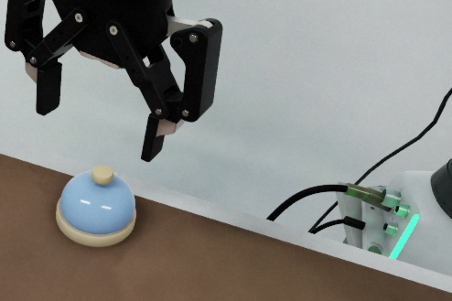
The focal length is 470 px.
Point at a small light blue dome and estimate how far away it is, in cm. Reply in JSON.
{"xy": [93, 205], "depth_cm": 35.6}
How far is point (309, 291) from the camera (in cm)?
37.2
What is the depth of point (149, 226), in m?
0.40
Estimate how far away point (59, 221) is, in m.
0.37
